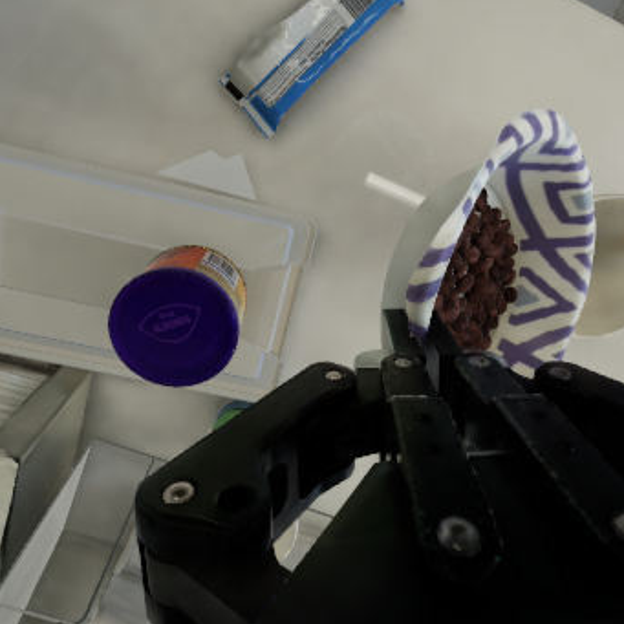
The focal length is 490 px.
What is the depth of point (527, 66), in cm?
35.8
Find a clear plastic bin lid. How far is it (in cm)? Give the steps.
Position in the image: (8, 304)
Opposite edges: (87, 369), (133, 173)
Size in pixels = sqrt((133 - 87)^2 + (369 - 173)^2) = 201 px
Real size ≈ 16.9 cm
Distance from the camera = focal length * real size / size in pixels = 490 * 16.9 / 201 = 41.2 cm
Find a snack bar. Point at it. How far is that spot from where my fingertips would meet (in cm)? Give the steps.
Where the fingertips would meet: at (405, 335), depth ≈ 17.2 cm
Snack bar: at (264, 83), depth ≈ 34.0 cm
Ahead = object depth - fingertip depth = 34.0 - 17.2 = 16.8 cm
Right of the fingertips ≈ -6.8 cm
Down from the fingertips ≈ -14.8 cm
Total distance = sqrt(ahead^2 + right^2 + down^2) = sqrt(16.8^2 + (-6.8)^2 + (-14.8)^2) = 23.4 cm
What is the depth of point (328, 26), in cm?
33.1
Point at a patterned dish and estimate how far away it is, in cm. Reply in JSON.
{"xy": [518, 183], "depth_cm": 22.2}
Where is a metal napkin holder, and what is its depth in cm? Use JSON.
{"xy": [46, 445], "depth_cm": 35.5}
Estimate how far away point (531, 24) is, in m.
0.350
